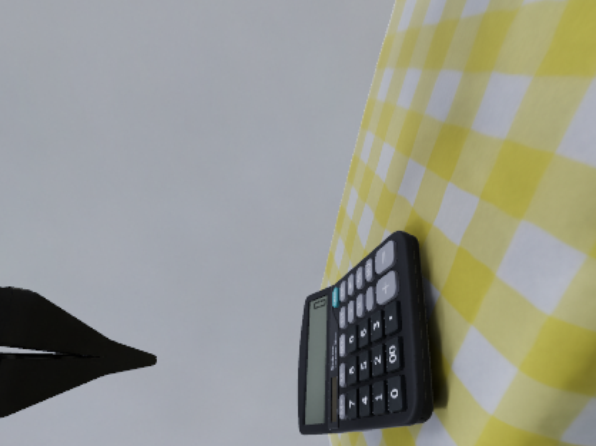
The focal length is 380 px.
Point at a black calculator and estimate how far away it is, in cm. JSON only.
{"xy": [365, 382], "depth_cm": 24.2}
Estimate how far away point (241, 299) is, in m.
0.840
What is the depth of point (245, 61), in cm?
62.9
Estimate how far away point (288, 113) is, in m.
0.680
